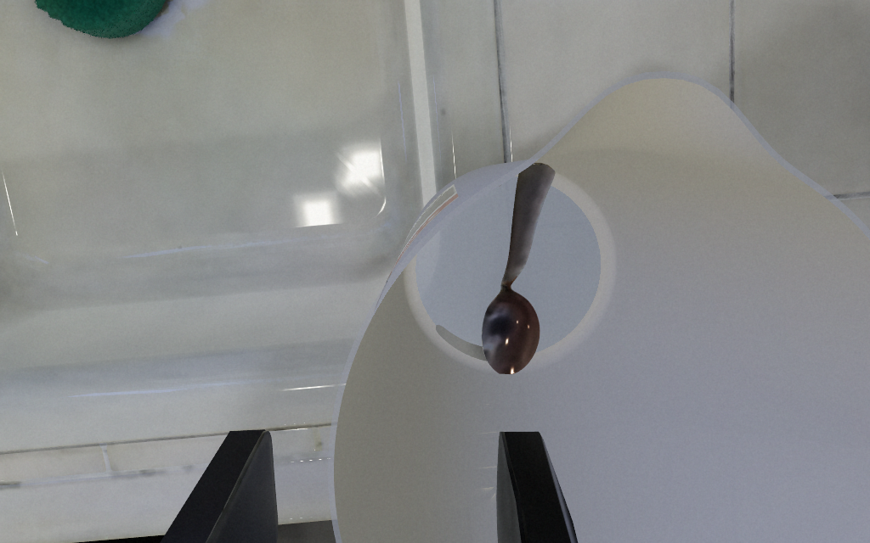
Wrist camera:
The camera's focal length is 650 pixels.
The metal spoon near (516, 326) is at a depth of 32.8 cm.
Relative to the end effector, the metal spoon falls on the right.
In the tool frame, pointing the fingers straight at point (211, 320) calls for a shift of 13.8 cm left and 8.0 cm down.
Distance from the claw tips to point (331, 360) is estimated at 24.2 cm.
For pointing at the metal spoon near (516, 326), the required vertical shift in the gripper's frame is down.
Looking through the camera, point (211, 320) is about 42.2 cm away.
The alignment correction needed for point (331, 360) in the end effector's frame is 4.7 cm left and 7.5 cm down.
